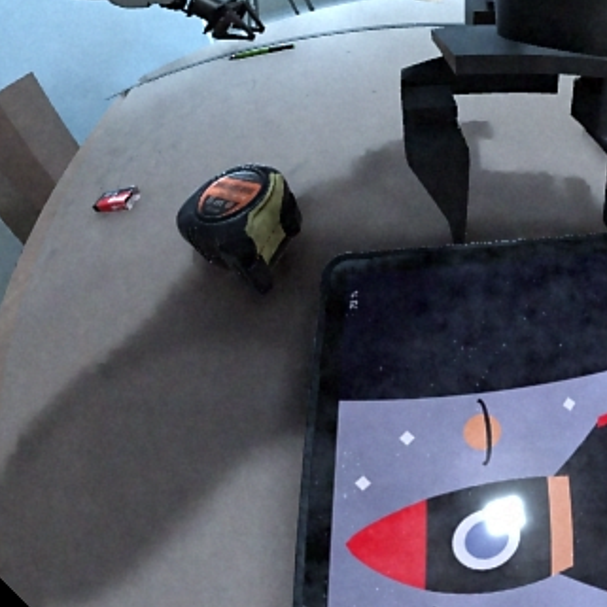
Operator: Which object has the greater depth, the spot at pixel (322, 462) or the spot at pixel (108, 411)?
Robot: The spot at pixel (108, 411)
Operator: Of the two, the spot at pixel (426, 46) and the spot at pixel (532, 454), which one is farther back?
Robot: The spot at pixel (426, 46)
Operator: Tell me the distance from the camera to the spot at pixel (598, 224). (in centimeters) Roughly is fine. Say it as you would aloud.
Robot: Thirteen centimetres
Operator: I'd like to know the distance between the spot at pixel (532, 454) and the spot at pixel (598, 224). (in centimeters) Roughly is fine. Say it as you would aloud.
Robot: Fourteen centimetres
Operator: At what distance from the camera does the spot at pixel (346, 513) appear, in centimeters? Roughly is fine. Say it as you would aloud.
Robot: Ten centimetres
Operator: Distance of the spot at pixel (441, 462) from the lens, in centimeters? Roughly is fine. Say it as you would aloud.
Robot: Ten centimetres
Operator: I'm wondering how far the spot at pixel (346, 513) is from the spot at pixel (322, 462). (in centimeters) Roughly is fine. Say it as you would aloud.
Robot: Two centimetres
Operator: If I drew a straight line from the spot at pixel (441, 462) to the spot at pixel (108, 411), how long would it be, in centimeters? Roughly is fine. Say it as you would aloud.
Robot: Seventeen centimetres
